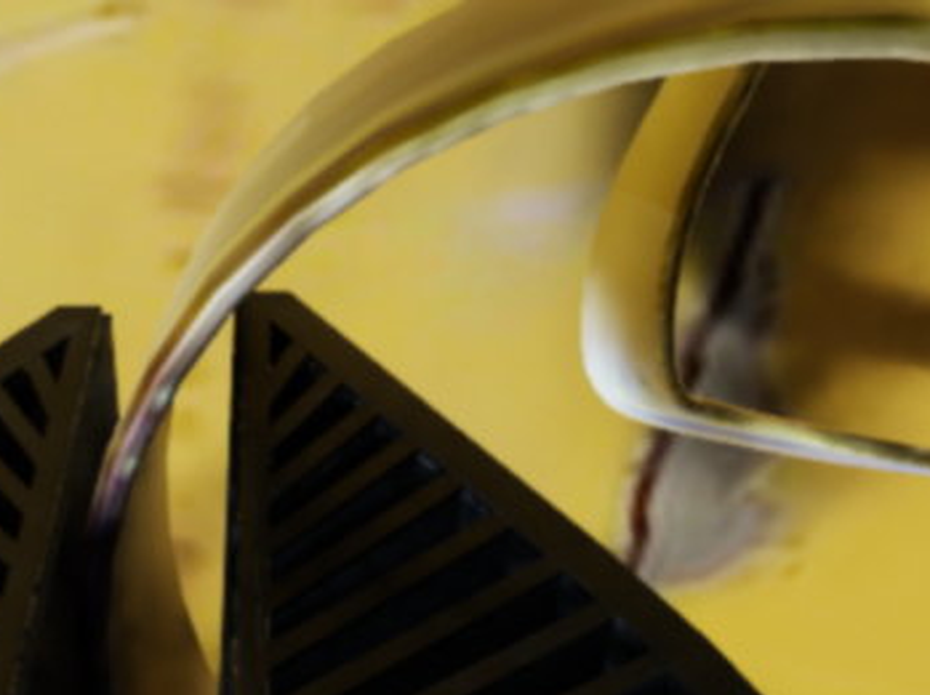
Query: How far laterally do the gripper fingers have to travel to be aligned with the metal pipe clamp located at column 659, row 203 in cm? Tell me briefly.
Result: For the metal pipe clamp located at column 659, row 203: 3.8 cm right.
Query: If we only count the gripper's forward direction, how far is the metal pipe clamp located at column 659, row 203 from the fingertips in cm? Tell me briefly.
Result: The metal pipe clamp located at column 659, row 203 is 3.9 cm ahead.
